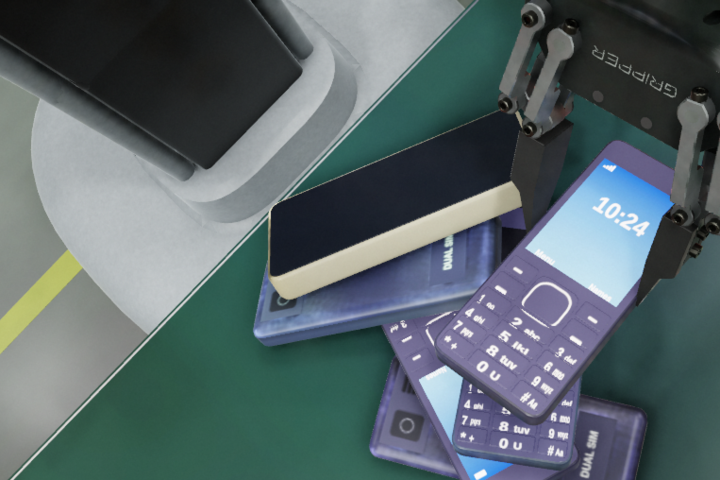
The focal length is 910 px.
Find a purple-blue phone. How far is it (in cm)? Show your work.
Pixel: (603, 257)
Edge pixels: (523, 238), (625, 319)
Apparent span = √((625 − 523)² + (319 − 238)²) = 130 px
True span ≈ 5.6 cm
Depth = focal length × true span / apparent span = 910 × 5.6 / 130 = 39.2 cm
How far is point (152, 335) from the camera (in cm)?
51.1
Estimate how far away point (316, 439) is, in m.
0.479
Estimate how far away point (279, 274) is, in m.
0.448
